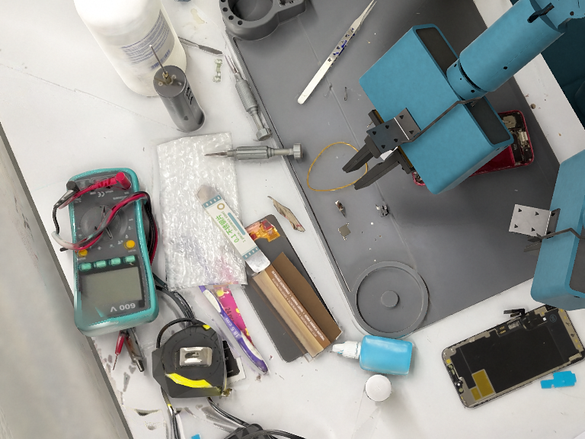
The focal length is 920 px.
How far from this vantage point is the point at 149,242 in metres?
1.040

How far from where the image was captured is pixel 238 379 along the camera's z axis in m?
1.014

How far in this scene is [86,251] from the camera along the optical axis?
0.998m

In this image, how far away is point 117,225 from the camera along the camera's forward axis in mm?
1011

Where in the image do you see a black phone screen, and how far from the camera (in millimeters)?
(545, 338), 1003 millimeters

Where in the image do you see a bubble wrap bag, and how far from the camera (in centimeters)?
(199, 262), 102.4 centimeters

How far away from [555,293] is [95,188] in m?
0.499

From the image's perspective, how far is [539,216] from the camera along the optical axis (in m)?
0.871

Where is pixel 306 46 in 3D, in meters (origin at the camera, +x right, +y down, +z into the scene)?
(0.017, -0.204, 1.093)

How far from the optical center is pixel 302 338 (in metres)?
1.013

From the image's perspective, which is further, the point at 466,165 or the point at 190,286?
the point at 190,286

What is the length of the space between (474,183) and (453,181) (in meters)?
0.165

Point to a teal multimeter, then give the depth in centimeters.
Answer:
(128, 277), 98.8 centimeters

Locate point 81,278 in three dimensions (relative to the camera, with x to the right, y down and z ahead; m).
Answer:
(-0.226, 0.063, 0.988)

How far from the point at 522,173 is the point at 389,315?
22.1 cm

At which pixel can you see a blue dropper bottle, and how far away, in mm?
[388, 360], 992 mm

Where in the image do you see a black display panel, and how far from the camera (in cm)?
[263,304], 102.9 cm

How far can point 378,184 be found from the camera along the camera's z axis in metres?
1.050

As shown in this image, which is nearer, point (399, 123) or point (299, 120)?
point (399, 123)

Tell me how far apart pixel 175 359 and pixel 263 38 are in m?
0.393

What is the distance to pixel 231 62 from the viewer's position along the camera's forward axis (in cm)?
108.8
